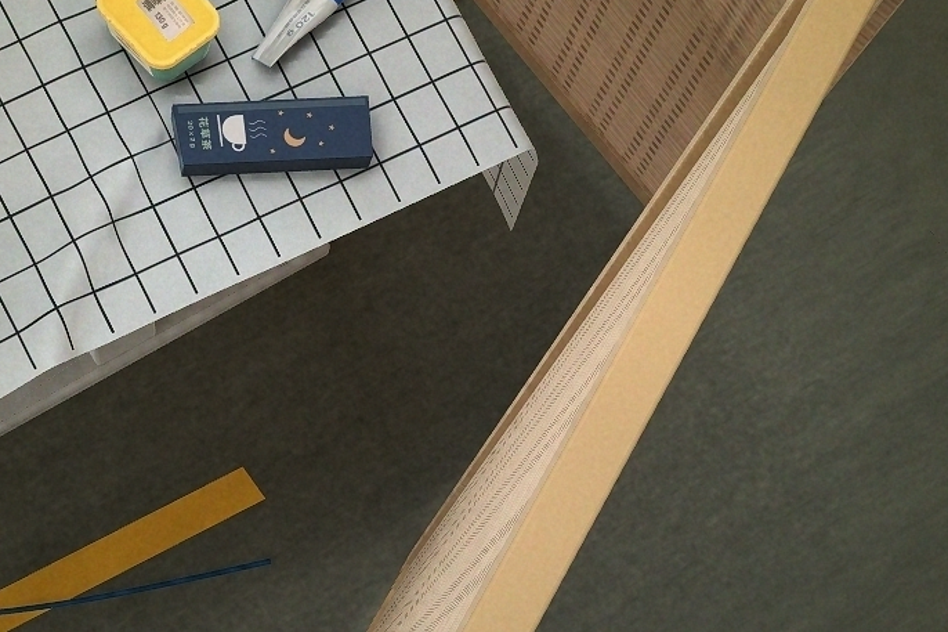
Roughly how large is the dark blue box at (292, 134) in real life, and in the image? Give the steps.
Real span ≈ 16.4 cm
Edges: (175, 140), (371, 131)
Span in pixels = √((371 − 175)² + (140 − 131)²) = 196 px
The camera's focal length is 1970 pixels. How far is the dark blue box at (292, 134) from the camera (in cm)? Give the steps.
Distance = focal length × real span ÷ span in pixels = 1970 × 16.4 ÷ 196 = 164.8 cm
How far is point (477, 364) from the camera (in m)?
2.416
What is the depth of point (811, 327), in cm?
247.3
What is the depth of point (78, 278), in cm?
162.2
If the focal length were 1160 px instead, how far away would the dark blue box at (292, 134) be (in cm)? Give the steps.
Distance = focal length × real span ÷ span in pixels = 1160 × 16.4 ÷ 196 = 97.1 cm
